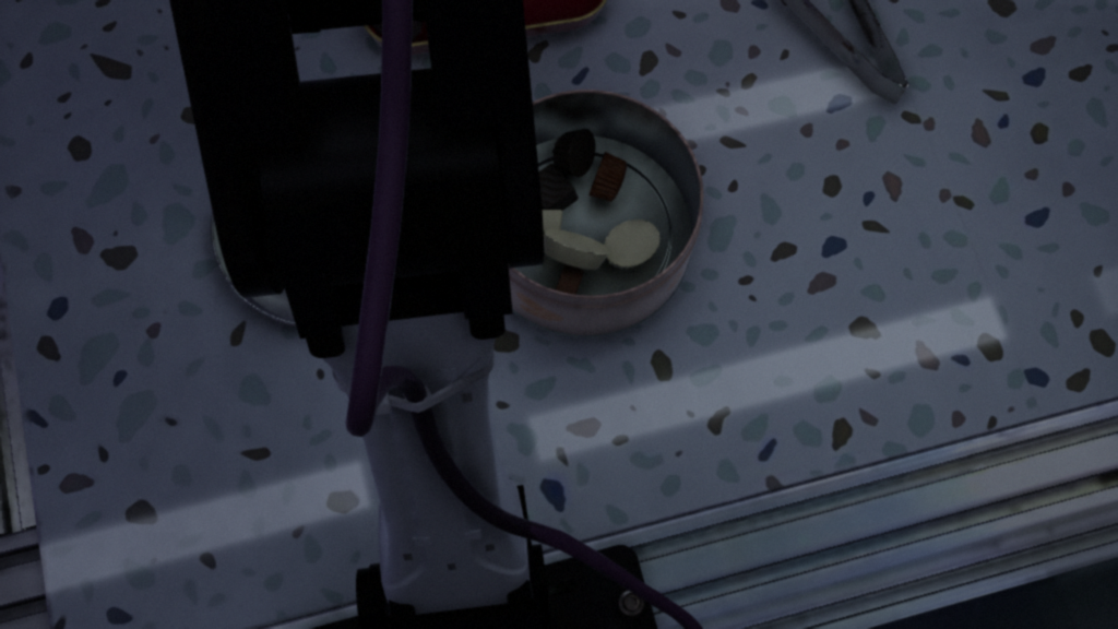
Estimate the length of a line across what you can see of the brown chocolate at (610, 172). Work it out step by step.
Physical span ≈ 2.9 cm
Edge pixels: (601, 199), (617, 157)
Apparent span = √((617 − 601)² + (199 − 157)²) = 45 px
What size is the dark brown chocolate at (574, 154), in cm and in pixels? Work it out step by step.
Physical span ≈ 2.8 cm
Edge pixels: (574, 131), (574, 175)
Apparent span = 175 − 131 = 44 px
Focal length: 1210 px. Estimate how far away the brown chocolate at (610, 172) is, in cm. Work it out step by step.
Depth = focal length × physical span ÷ apparent span = 1210 × 2.9 ÷ 45 = 78.0 cm
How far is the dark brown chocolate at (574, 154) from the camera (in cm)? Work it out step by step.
Depth = focal length × physical span ÷ apparent span = 1210 × 2.8 ÷ 44 = 77.0 cm
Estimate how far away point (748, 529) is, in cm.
71.0
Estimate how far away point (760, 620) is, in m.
0.684
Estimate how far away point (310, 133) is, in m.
0.336
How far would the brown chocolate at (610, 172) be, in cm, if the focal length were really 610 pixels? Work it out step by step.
Depth = focal length × physical span ÷ apparent span = 610 × 2.9 ÷ 45 = 39.3 cm
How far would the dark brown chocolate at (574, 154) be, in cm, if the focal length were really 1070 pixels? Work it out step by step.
Depth = focal length × physical span ÷ apparent span = 1070 × 2.8 ÷ 44 = 68.1 cm
